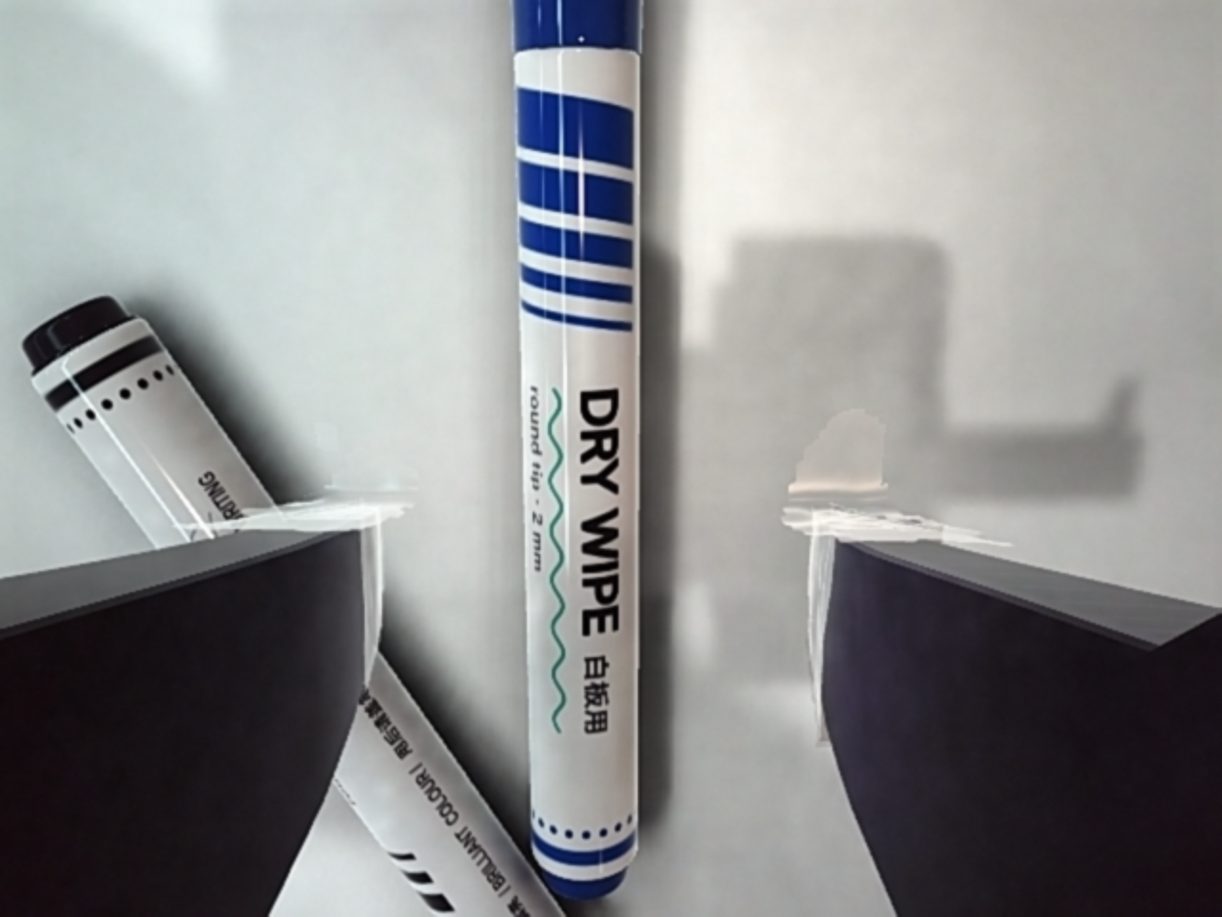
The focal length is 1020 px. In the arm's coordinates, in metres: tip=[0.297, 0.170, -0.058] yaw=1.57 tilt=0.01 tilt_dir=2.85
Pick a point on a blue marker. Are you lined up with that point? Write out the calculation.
Blue marker: at (579, 161)
Where the gripper would land: (598, 497)
Offset right in the picture ≈ -0.002 m
Offset up in the picture ≈ 0.040 m
Picture right, in the arm's axes = (cos(yaw), sin(yaw)) = (cos(1.57), sin(1.57)) = (0.001, 1.000)
Picture up, in the arm's axes = (-sin(yaw), cos(yaw)) = (-1.000, 0.001)
Move = offset right · picture right + offset up · picture up = -0.002 · (0.001, 1.000) + 0.040 · (-1.000, 0.001) = (-0.040, -0.002) m
Goal = tip + move = (0.297, 0.170) + (-0.040, -0.002) = (0.257, 0.168) m
Distance to move = √((-0.040)² + (-0.002)²) = 0.040 m
Lined up (within 0.02 m)? 0.040 ≥ 0.02, so no
